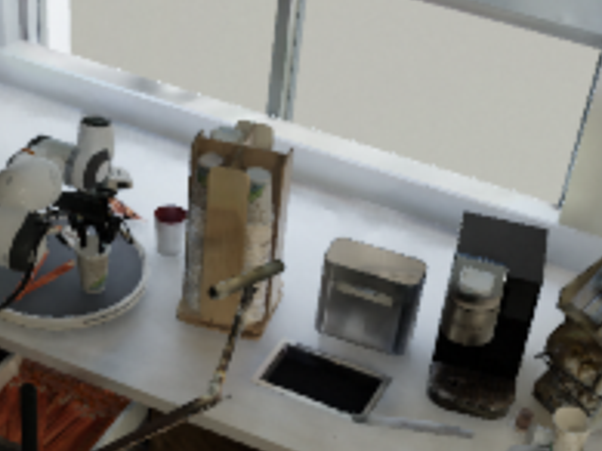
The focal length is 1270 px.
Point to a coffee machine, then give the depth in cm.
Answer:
[480, 328], 278.6 cm

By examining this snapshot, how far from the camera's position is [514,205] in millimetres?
3475

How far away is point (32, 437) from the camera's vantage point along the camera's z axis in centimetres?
212.3

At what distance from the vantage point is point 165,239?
3.268 metres

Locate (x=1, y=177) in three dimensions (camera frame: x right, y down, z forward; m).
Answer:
(-0.588, -0.094, 2.496)

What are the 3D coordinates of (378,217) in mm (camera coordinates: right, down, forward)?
(214, -20, 3552)

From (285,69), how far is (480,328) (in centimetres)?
117.3

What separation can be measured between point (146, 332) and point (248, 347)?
248mm

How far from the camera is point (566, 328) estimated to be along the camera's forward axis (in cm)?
290.8

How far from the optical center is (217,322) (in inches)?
120.28

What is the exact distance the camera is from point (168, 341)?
119.08 inches

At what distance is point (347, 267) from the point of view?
2976mm

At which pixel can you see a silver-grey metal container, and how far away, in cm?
(356,273), 297.3 cm

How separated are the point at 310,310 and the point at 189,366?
37.7 centimetres

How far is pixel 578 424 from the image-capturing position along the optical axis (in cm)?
281.4

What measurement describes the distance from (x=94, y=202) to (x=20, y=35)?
1.255m
